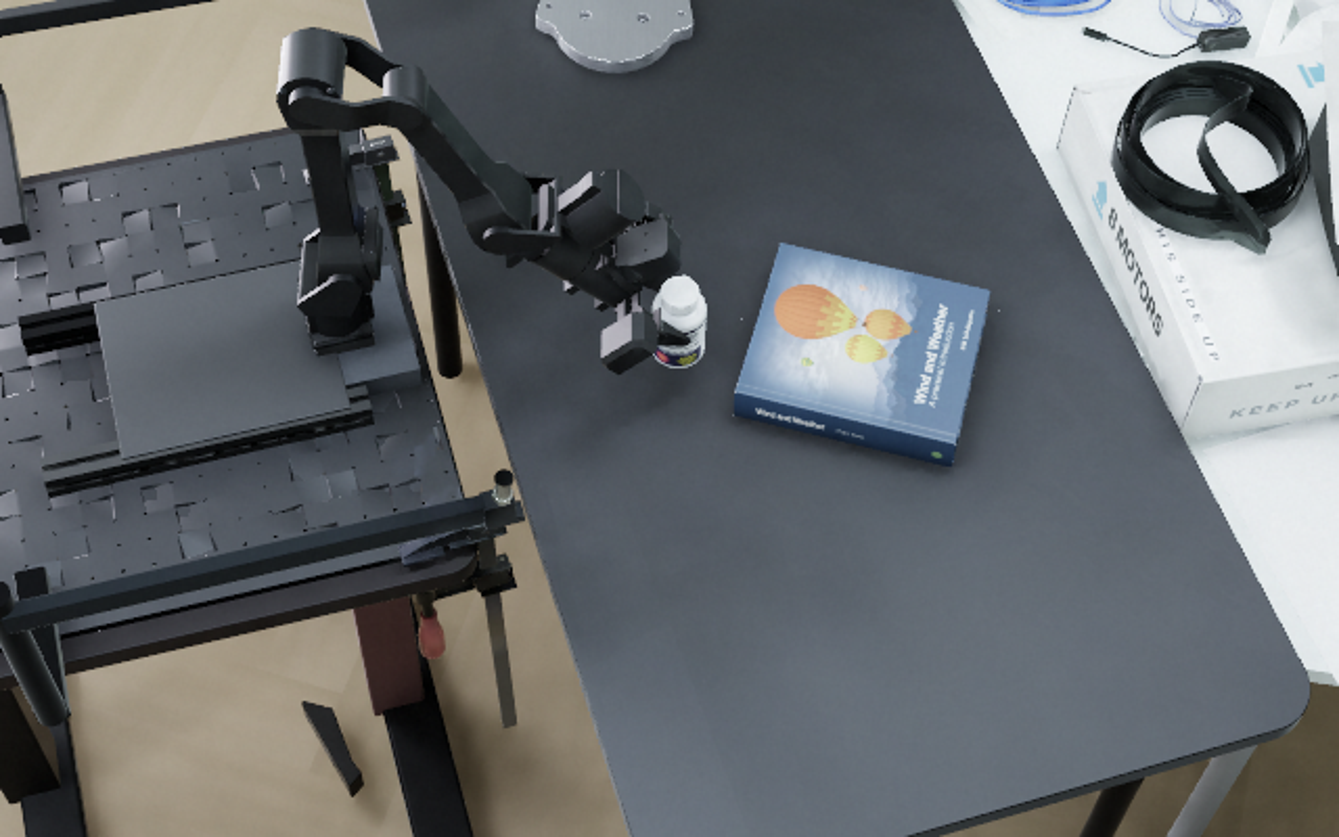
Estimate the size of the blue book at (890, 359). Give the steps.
Real size: about 23.6 cm
Edge pixels: (755, 327), (972, 379)
Size in the image = sqrt((972 - 755)^2 + (379 - 327)^2) = 223 px
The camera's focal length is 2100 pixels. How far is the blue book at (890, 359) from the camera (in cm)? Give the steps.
Depth = focal length * real size / size in the image = 2100 * 23.6 / 223 = 222.2 cm
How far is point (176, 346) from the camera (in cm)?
216.7
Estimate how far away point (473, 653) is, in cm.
288.8
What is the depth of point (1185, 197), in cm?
223.7
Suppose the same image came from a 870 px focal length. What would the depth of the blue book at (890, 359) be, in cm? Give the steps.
Depth = focal length * real size / size in the image = 870 * 23.6 / 223 = 92.1 cm
